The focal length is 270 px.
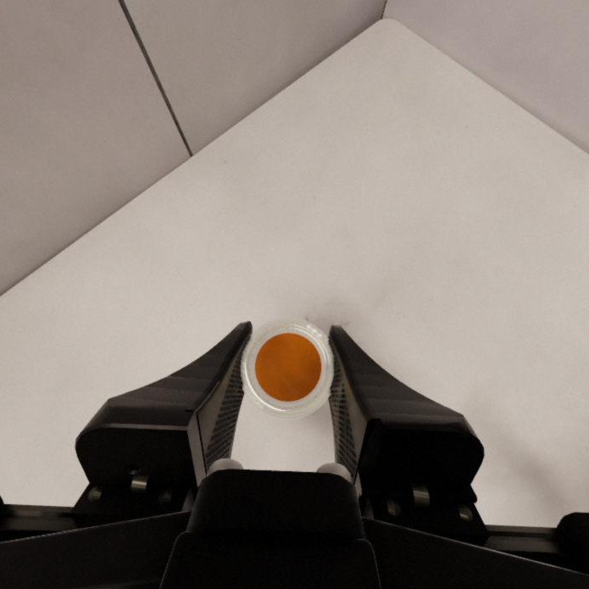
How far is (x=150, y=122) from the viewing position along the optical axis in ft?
0.968

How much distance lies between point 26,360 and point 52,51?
29.3cm

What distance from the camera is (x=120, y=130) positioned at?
27.9cm

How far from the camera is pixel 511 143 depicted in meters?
0.381

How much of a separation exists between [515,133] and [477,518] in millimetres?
509

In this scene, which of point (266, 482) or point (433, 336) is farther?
point (433, 336)

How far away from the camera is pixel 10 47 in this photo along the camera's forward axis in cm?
19.1

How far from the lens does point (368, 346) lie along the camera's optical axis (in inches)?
11.92

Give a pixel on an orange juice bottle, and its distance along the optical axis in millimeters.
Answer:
(269, 375), 149 millimeters

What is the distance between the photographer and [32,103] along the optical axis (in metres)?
0.219

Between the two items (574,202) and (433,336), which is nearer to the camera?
(433,336)

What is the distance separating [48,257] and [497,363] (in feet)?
1.765

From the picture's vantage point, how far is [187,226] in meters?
0.338

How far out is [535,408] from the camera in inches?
11.35

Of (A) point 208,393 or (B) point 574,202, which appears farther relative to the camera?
(B) point 574,202

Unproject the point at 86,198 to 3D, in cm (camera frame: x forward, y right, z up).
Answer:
(30.4, -23.5, 10.7)

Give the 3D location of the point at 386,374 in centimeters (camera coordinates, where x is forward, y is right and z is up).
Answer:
(8.2, 2.8, -2.5)

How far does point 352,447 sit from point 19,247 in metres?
0.394
